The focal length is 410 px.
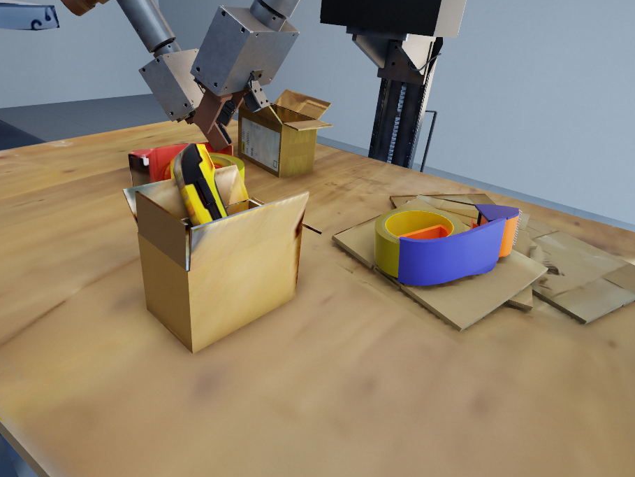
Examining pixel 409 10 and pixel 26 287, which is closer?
pixel 26 287

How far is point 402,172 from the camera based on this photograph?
0.85 m

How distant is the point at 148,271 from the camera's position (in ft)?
1.20

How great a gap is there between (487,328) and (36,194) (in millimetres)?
630

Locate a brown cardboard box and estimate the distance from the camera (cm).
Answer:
(274, 143), 72.9 cm

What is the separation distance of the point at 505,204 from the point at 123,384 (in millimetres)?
680

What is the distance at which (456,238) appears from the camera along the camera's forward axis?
43.6cm

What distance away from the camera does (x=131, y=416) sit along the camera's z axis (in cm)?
29.3

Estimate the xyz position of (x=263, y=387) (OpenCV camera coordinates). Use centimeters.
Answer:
(-4.5, 12.1, 33.0)

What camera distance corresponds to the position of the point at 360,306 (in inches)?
17.26

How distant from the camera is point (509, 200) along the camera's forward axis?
77.1 centimetres

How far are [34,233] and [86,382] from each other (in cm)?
27.2

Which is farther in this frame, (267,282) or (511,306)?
(511,306)

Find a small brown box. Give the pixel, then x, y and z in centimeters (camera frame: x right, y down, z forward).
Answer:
[251, 282], at (-6.1, 4.0, 37.4)

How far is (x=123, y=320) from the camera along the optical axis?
1.244ft

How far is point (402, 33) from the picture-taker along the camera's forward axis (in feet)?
3.00

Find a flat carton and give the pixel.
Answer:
(525,294)

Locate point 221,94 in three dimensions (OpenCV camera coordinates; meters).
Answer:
(-0.113, -0.170, 0.482)

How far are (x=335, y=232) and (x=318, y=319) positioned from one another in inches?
7.64

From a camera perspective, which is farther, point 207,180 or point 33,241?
point 33,241
